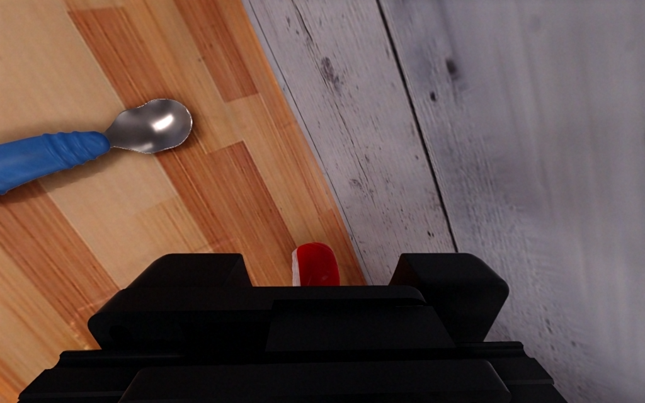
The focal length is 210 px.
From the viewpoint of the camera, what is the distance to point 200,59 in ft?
0.516

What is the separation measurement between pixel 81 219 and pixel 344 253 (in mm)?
199

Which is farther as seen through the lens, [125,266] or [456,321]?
[125,266]

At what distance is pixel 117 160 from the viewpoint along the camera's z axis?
0.457 feet

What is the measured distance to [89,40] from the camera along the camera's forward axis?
13.2 cm

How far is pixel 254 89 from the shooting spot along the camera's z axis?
174 millimetres

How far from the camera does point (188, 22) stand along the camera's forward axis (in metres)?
0.153

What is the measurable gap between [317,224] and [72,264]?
0.169m

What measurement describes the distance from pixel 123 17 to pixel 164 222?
0.138 m

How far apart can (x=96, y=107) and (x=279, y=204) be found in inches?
5.29

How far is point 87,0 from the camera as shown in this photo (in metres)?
0.131

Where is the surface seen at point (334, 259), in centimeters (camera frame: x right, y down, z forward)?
(0.9, 4.2, 15.0)

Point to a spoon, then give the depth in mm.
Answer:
[22,160], 110 mm

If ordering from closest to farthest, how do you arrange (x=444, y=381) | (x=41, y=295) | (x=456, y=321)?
(x=444, y=381) < (x=456, y=321) < (x=41, y=295)

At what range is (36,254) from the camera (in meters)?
0.125

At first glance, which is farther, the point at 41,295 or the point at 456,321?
the point at 41,295

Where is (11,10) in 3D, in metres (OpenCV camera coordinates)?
(-0.176, -0.108, 0.118)

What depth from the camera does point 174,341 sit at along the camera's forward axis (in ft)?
0.125
